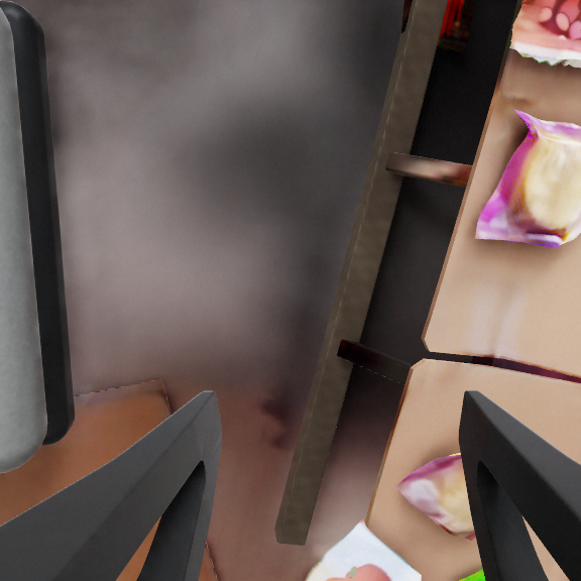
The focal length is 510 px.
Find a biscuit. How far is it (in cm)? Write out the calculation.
Location: (566, 184)
Opposite edges: (527, 242), (567, 123)
Size in the image = √((567 − 527)² + (242 − 123)²) = 126 px
Real size ≈ 5.8 cm
Distance = focal length × real size ÷ size in the image = 510 × 5.8 ÷ 126 = 23.5 cm
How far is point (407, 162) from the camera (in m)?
0.676
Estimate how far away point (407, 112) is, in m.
0.691
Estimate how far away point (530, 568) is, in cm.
8.9
